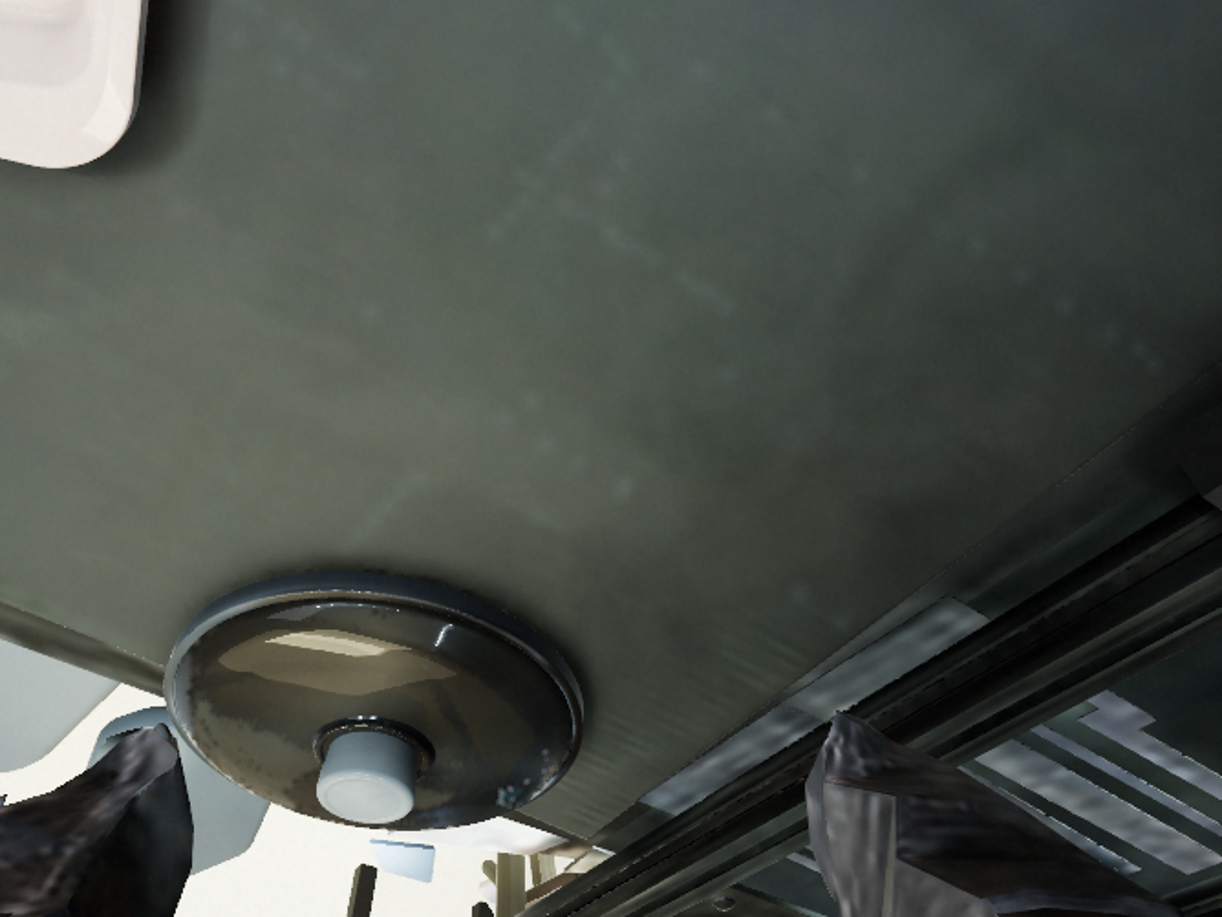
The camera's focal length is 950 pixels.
### What is the distance between the camera and the large black pot lid?
26 centimetres

### Actual length of the large black pot lid, please.
12 centimetres

